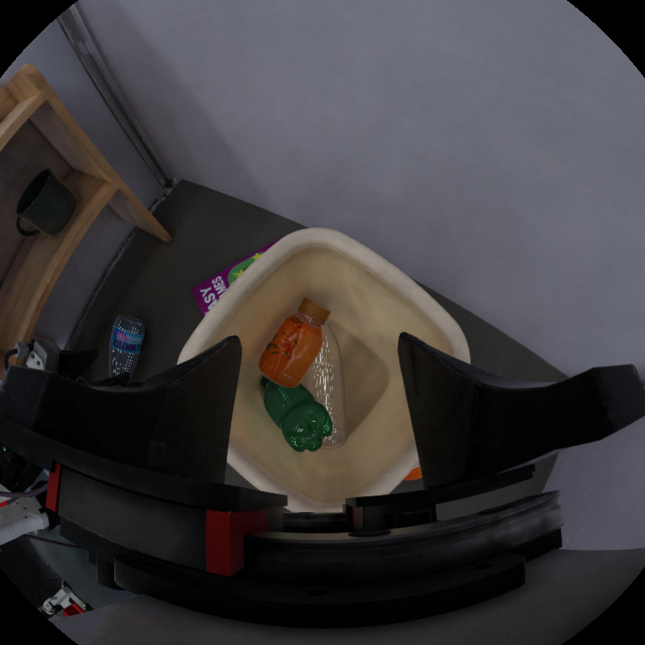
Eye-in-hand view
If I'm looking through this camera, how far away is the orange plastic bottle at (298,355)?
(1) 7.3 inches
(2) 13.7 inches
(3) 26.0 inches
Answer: 2
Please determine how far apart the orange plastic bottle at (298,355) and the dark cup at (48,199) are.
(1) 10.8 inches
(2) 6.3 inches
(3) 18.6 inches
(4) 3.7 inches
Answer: 3
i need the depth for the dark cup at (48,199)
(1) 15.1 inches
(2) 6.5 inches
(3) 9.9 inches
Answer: 3
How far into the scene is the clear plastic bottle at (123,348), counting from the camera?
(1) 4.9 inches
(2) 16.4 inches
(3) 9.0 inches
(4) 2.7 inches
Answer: 2
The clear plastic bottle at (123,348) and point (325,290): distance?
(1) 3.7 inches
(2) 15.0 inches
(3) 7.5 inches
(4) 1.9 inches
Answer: 2
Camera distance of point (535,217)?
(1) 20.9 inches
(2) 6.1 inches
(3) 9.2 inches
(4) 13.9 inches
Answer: 3
